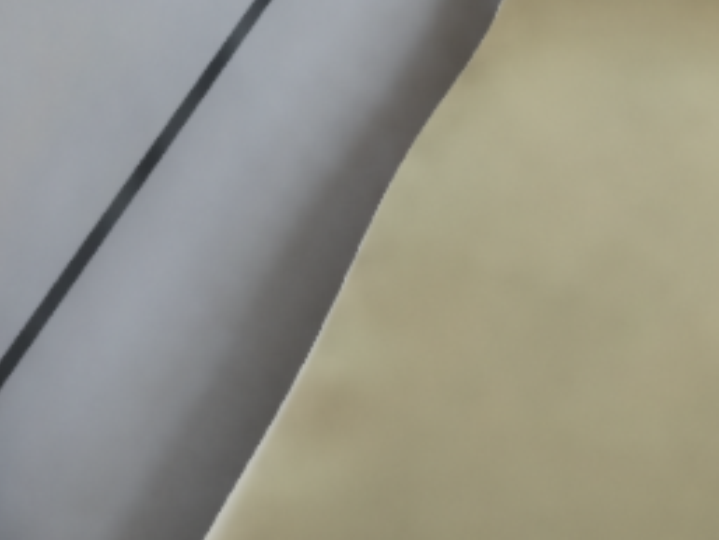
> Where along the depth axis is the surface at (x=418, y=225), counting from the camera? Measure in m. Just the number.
0.114
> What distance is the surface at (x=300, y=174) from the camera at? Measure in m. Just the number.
0.125
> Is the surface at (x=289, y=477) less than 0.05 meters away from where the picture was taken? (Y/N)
N
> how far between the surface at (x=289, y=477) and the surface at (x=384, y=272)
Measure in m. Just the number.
0.014
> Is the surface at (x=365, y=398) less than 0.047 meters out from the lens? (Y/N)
N
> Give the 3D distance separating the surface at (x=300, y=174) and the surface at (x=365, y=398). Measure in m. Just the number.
0.023
